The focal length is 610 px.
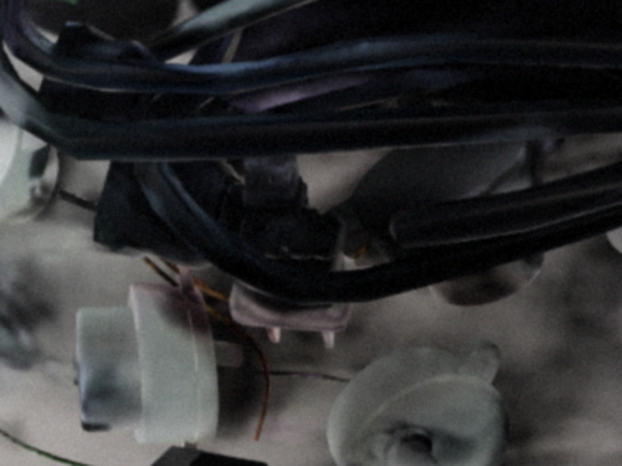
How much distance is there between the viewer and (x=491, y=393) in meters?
0.102

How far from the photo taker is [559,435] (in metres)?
0.127

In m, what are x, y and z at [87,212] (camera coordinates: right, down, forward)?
(-0.056, -0.004, 0.145)

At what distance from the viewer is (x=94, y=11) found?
14.1 cm

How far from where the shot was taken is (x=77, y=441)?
0.153 metres

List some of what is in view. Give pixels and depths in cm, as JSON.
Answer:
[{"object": "motor", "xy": [431, 413], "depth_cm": 10.0}]

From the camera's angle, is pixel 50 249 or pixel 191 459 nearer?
pixel 191 459

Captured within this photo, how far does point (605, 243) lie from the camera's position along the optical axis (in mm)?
121

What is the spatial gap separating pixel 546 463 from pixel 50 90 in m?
0.131

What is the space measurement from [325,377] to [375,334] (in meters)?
0.015

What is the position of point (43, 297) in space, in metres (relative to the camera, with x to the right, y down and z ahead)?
(-0.071, 0.019, 0.151)

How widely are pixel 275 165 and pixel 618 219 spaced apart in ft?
0.157

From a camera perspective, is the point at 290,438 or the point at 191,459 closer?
the point at 191,459

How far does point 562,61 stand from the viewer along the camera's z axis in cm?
5.8

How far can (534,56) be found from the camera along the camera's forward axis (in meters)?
0.058

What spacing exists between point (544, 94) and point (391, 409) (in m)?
0.063

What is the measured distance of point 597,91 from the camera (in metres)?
0.101
